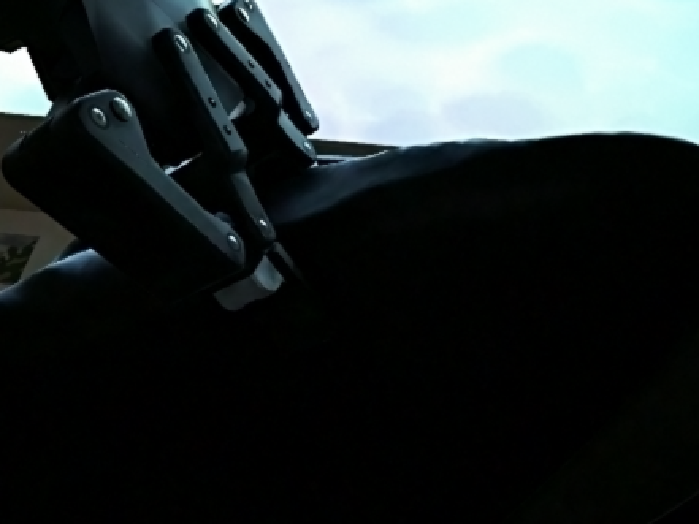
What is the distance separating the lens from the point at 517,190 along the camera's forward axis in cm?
20.6

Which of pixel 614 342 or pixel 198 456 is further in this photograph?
pixel 198 456

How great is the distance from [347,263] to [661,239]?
0.09m

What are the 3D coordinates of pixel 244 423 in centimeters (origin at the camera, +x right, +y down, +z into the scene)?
(-3.7, 5.6, 24.0)

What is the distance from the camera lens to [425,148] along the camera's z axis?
224mm

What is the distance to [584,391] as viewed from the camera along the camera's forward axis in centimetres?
21.9

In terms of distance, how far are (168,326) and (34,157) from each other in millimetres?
87

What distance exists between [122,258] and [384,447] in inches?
4.48

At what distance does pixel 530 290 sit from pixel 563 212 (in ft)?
0.08

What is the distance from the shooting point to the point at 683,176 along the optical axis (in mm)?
197

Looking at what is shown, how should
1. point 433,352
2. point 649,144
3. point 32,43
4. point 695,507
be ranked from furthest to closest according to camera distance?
1. point 695,507
2. point 433,352
3. point 649,144
4. point 32,43

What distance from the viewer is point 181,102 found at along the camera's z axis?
197 mm

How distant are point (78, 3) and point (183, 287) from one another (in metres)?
0.08

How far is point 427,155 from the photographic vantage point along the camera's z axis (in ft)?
0.72

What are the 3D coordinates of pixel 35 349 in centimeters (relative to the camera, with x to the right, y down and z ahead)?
(-11.0, 3.1, 24.2)

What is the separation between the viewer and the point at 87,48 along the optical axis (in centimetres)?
17.4

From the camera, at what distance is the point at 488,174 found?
0.21 metres

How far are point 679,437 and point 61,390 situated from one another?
0.21 meters

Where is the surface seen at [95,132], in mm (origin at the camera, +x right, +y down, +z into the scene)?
(-57, -29, 155)

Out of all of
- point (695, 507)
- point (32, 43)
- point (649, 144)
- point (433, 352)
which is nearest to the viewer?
point (32, 43)

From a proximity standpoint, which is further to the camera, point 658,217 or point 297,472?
point 297,472

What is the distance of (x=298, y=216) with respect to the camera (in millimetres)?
227

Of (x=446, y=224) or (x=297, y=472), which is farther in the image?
(x=297, y=472)
